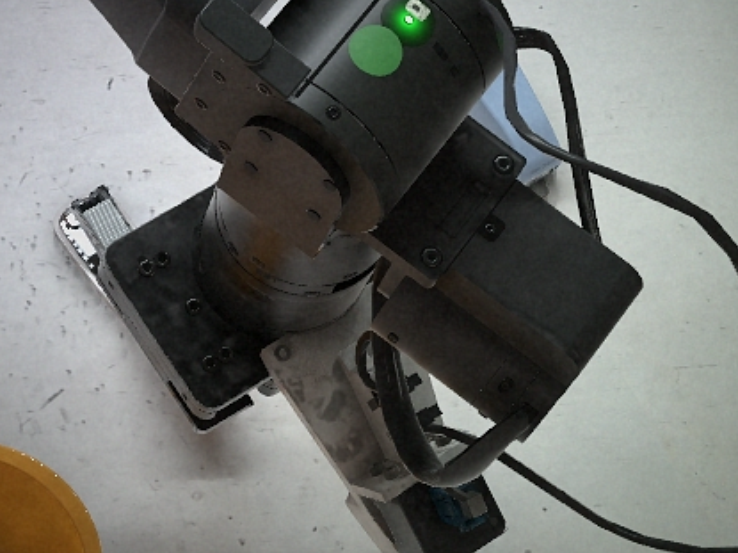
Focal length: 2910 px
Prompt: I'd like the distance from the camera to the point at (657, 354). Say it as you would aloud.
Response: one hundred thirteen centimetres

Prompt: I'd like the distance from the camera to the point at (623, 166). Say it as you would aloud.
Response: one hundred seventeen centimetres

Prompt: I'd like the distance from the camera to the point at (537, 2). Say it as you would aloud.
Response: one hundred twenty centimetres

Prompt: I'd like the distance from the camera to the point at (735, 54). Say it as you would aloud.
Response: one hundred twenty centimetres

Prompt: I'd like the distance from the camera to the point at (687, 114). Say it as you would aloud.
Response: one hundred eighteen centimetres

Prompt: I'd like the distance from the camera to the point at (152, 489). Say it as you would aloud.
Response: one hundred nine centimetres

